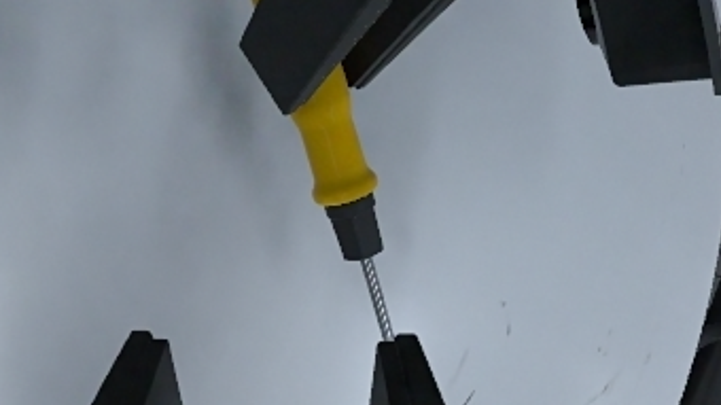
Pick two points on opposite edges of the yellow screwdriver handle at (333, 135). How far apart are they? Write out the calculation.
Actual span ≈ 1.5 cm
Opposite edges: (303, 145), (356, 128)
Span in pixels = √((356 - 303)² + (145 - 128)²) = 56 px
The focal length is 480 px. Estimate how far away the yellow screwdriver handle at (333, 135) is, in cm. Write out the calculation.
Depth = focal length · actual span / span in pixels = 480 · 1.5 / 56 = 12.9 cm
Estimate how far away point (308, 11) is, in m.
0.09
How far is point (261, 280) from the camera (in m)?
0.18
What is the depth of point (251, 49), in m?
0.12
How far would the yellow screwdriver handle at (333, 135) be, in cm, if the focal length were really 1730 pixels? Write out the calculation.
Depth = focal length · actual span / span in pixels = 1730 · 1.5 / 56 = 46.3 cm
